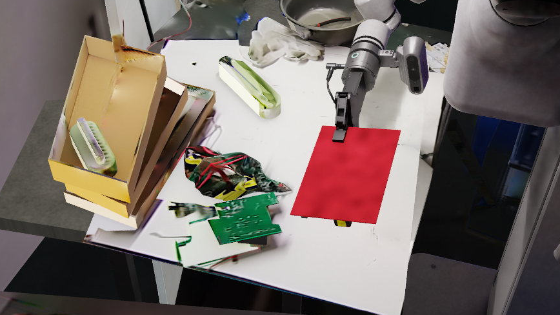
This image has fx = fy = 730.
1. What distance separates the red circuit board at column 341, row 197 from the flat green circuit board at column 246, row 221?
0.153 meters
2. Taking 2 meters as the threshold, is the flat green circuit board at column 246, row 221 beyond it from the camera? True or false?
False
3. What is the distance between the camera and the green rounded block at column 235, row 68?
1.360 meters
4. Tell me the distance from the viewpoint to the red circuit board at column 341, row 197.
1.037 meters
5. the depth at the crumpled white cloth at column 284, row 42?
1.458 meters
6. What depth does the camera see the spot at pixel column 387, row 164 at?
1.062 meters
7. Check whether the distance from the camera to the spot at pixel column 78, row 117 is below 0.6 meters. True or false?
False
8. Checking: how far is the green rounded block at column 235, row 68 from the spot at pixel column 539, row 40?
0.636 meters
